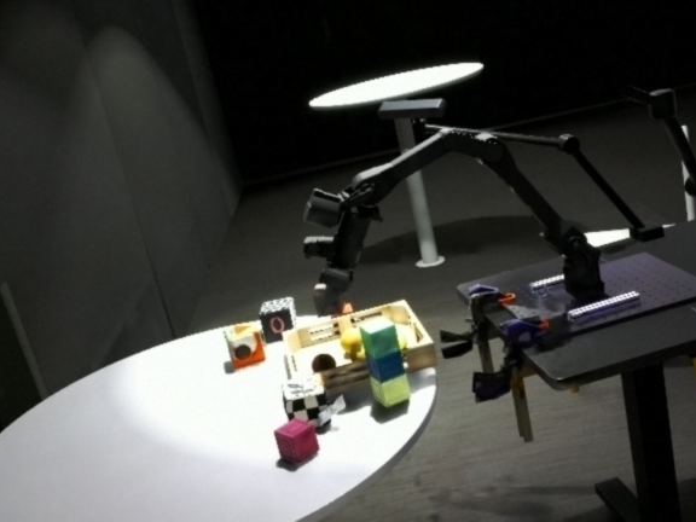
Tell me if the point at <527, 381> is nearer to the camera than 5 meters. yep
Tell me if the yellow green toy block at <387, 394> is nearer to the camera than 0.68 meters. nope
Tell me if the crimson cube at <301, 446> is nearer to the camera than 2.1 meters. yep
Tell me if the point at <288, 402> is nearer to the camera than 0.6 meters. nope
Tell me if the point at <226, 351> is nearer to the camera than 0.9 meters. nope
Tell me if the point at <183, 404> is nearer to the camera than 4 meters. yep
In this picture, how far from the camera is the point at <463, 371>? around 3.25 meters
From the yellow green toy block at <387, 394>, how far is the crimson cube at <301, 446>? around 0.21 meters
